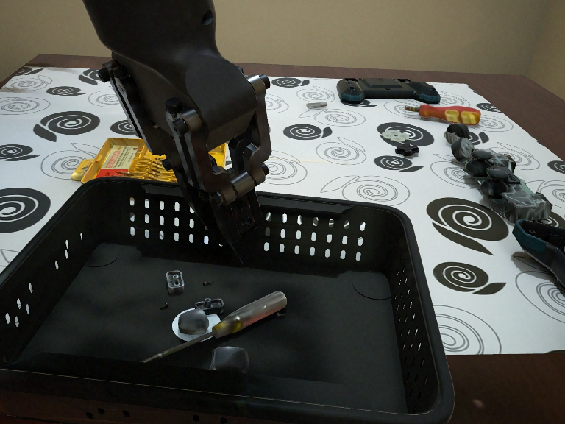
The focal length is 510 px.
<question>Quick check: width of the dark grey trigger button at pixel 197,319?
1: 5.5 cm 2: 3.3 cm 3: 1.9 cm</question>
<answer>3</answer>
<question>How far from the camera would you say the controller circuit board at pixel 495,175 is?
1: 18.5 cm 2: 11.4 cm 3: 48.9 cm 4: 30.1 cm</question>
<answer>3</answer>
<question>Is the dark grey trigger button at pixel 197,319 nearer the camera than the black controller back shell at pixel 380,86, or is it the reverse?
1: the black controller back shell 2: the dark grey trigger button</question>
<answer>2</answer>
